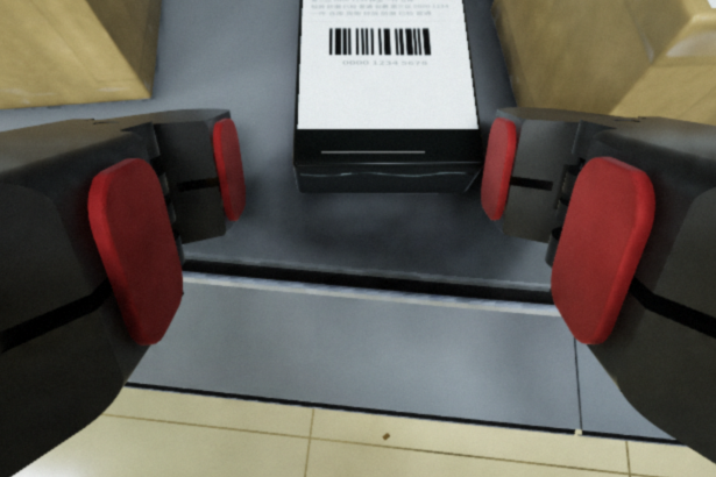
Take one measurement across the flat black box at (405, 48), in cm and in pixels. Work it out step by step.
True span ≈ 7.7 cm
Endpoints: (296, 48), (470, 48)
Span in pixels = 470 - 296 = 174 px
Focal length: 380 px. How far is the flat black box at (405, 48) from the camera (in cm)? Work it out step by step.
Depth = focal length · true span / span in pixels = 380 · 7.7 / 174 = 16.8 cm
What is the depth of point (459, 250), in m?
0.167
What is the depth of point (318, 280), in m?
0.172
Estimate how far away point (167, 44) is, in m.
0.208
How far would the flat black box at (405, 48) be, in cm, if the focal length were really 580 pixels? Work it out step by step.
Depth = focal length · true span / span in pixels = 580 · 7.7 / 174 = 25.7 cm
